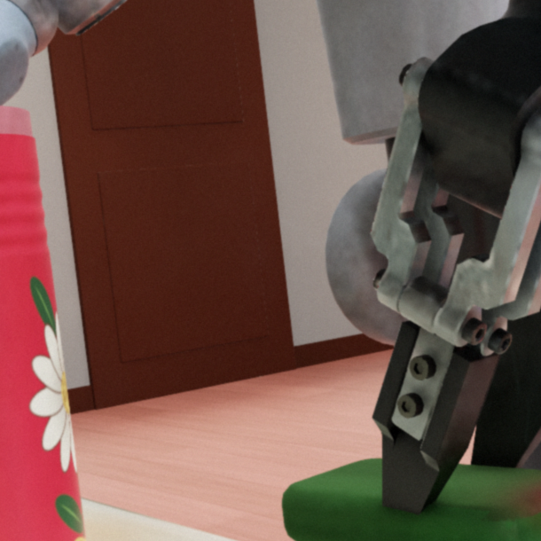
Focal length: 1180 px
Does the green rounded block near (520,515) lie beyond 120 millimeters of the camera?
yes

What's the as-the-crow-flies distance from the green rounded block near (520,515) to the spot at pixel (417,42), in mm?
525 millimeters

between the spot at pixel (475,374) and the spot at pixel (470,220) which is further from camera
the spot at pixel (470,220)

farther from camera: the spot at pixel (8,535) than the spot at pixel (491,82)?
yes

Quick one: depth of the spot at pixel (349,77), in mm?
817 millimeters

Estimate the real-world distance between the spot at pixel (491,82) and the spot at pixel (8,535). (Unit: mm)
331 millimeters

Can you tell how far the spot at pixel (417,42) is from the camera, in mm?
754 millimeters

